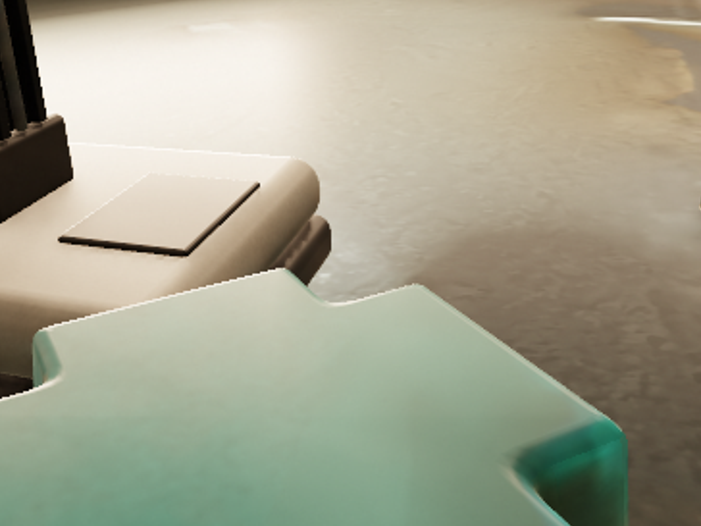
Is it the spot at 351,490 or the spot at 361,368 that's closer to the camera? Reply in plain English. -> Depth-wise, of the spot at 351,490 and the spot at 361,368, the nearer is the spot at 351,490.
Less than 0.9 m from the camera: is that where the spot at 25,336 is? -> yes
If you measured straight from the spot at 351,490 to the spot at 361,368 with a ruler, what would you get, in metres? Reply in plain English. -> Measured point to point, the spot at 351,490 and the spot at 361,368 are 0.080 m apart.
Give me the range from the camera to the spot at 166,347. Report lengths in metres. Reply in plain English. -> The scene depth at the spot at 166,347 is 0.384 m.
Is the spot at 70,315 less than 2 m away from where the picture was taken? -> yes
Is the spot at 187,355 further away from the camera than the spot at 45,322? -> no
